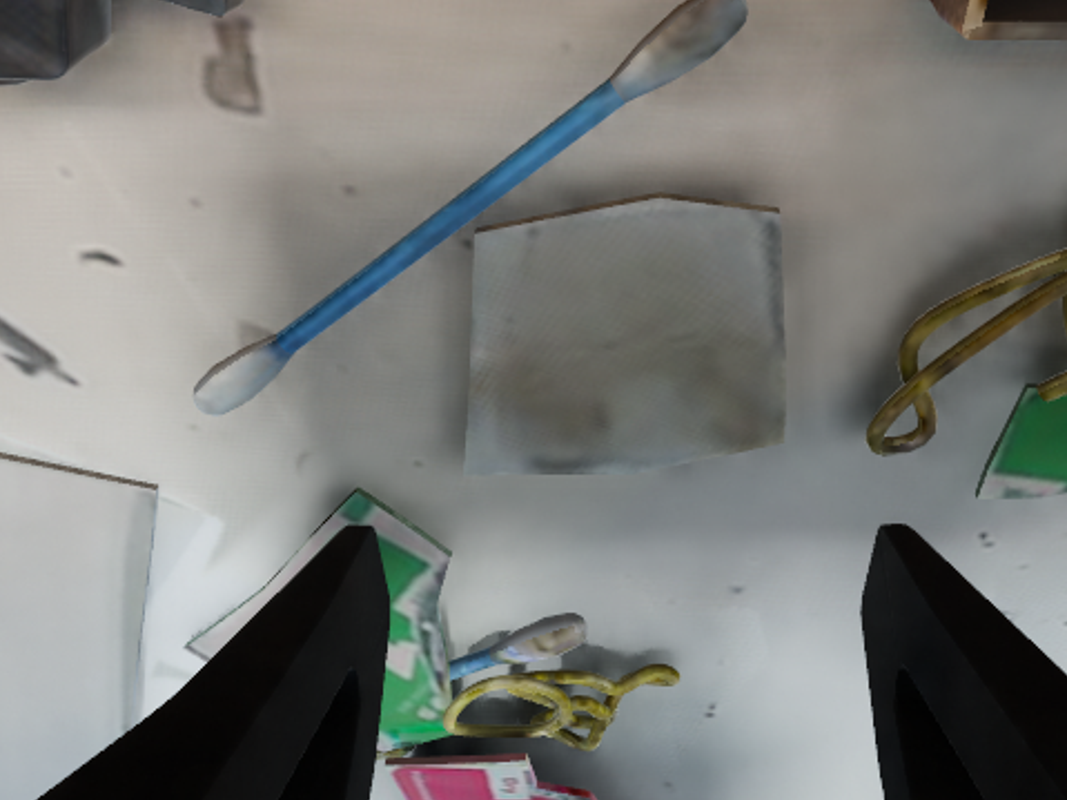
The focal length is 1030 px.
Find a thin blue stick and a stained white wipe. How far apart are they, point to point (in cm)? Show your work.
Thin blue stick: at (662, 47), depth: about 10.5 cm
Stained white wipe: at (589, 339), depth: about 12.7 cm
Offset across the image: about 2.9 cm
Depth offset = 12.7 - 10.5 = 2.2 cm
Straight-line distance = sqrt(offset across the image^2 + depth offset^2) = sqrt(2.9^2 + 2.2^2) = 3.6 cm
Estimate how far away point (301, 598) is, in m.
0.092
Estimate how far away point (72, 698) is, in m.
0.163
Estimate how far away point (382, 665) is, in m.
0.112
